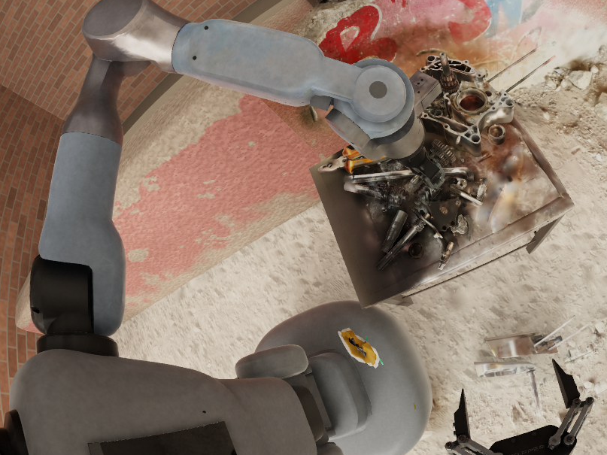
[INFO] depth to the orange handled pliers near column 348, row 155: 73.3 centimeters.
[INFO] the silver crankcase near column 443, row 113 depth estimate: 63.0 centimeters.
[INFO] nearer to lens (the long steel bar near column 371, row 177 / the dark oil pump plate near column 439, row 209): The dark oil pump plate.
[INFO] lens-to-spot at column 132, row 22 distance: 27.1 centimeters.
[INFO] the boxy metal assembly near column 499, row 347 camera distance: 71.0 centimeters.
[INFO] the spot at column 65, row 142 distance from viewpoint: 27.9 centimeters.
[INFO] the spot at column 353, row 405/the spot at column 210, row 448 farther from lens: The spot at column 353, row 405.
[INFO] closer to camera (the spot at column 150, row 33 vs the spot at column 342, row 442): The spot at column 150, row 33.
